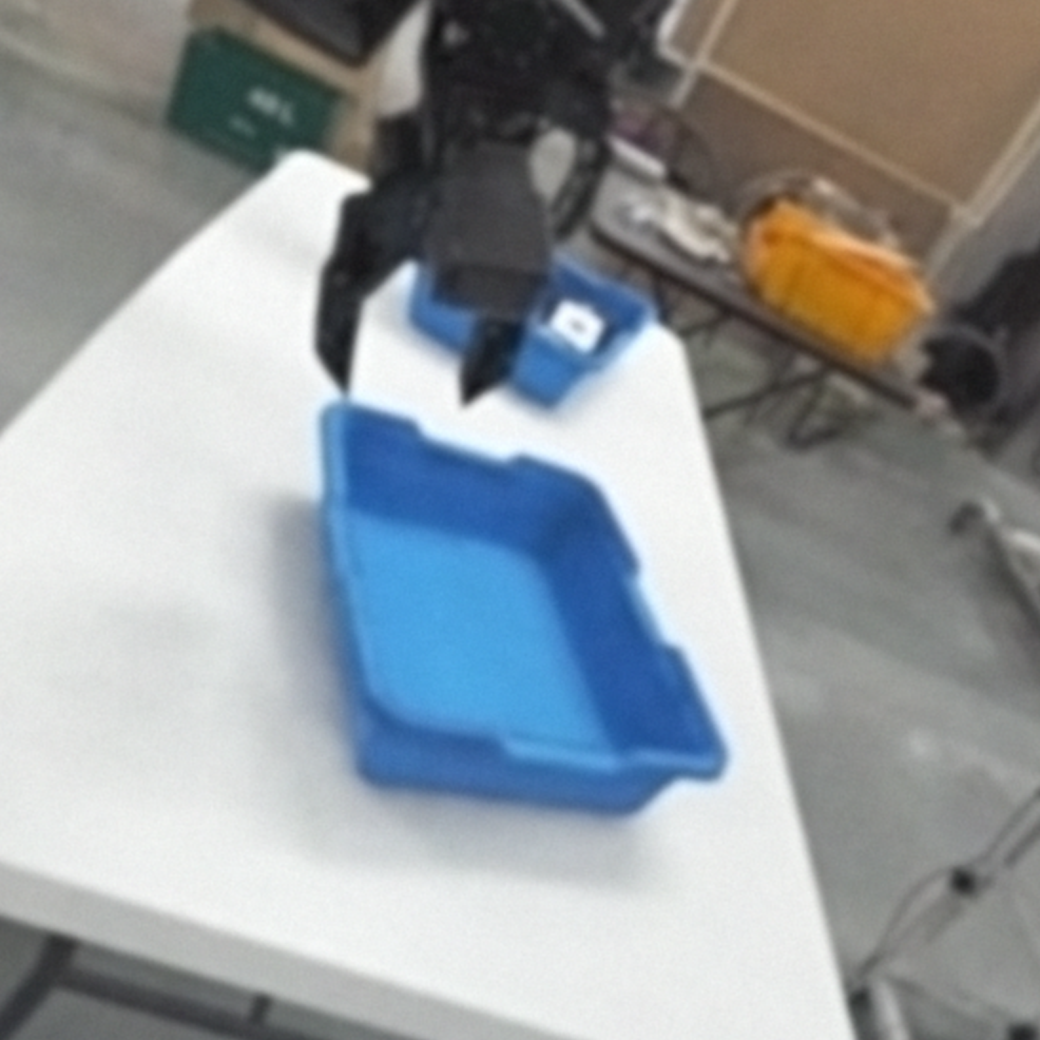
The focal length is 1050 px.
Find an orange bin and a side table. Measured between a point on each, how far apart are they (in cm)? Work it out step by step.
Orange bin: at (789, 240), depth ~ 198.9 cm
Side table: at (858, 369), depth ~ 206.0 cm
Gap in the image plane ~ 27.6 cm
Depth gap = 206.0 - 198.9 = 7.1 cm
Straight-line distance = sqrt(gap in the image plane**2 + depth gap**2) = sqrt(27.6**2 + 7.1**2) = 28.5 cm
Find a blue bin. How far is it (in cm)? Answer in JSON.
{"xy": [466, 596], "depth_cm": 77.8}
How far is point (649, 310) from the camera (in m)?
1.310
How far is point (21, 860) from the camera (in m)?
0.464
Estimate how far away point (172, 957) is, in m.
0.494
